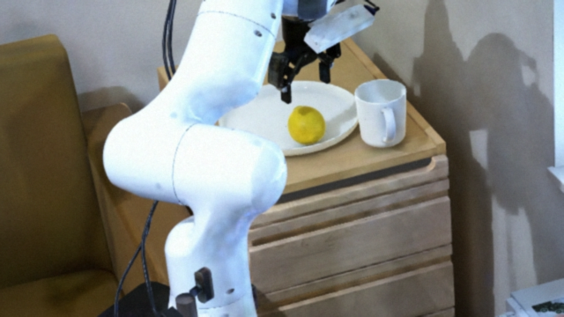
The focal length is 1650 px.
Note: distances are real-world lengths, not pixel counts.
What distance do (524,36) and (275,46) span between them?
0.73m

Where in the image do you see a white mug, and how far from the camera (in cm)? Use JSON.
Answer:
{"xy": [383, 108], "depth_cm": 289.3}

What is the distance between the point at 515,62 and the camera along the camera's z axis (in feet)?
9.26

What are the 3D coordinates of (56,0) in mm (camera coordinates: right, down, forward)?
(-462, -325, 3384)

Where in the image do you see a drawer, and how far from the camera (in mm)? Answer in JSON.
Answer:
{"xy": [370, 230], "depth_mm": 2953}

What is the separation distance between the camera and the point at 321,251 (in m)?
2.94

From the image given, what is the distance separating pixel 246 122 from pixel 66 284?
0.47 meters

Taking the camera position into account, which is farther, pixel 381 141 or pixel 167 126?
pixel 381 141

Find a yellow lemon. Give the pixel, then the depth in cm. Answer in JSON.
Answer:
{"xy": [311, 124], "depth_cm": 293.3}

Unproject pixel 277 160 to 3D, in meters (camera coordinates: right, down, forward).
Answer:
(-0.006, 0.003, 2.093)

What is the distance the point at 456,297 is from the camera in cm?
340.2

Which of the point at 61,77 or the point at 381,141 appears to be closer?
the point at 381,141

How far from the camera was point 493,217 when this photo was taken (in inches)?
121.83

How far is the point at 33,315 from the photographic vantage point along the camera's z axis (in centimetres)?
306.2

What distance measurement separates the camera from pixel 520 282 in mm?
3037

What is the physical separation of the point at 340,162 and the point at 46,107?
59.7cm

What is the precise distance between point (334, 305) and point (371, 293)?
0.07 metres

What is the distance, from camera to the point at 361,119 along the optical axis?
9.619 ft

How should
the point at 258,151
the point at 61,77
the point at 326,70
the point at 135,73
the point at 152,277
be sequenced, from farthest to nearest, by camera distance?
the point at 135,73
the point at 61,77
the point at 326,70
the point at 152,277
the point at 258,151

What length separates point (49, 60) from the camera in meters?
3.12
